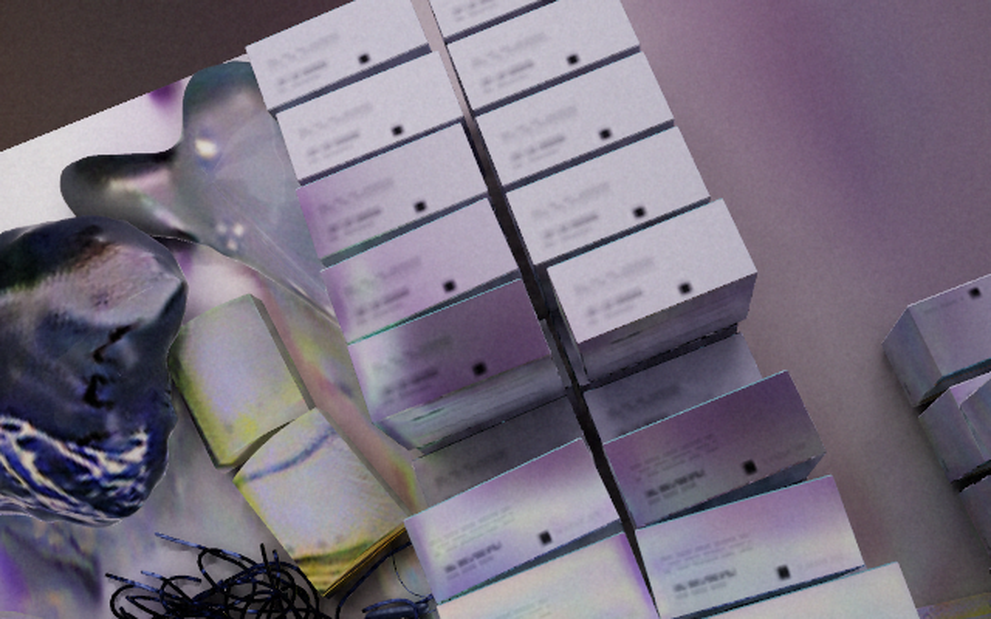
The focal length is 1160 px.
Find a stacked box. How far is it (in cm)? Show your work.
Position in the image: (408, 270)
Edges: (332, 304), (505, 238)
Size in pixels = √((505 − 332)² + (304 − 238)²) = 185 px
Actual size ≈ 10.1 cm
Distance = focal length × actual size ÷ size in pixels = 1160 × 10.1 ÷ 185 = 63.3 cm
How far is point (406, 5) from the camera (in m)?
0.679
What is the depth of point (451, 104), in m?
0.656
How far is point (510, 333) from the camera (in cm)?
61.3
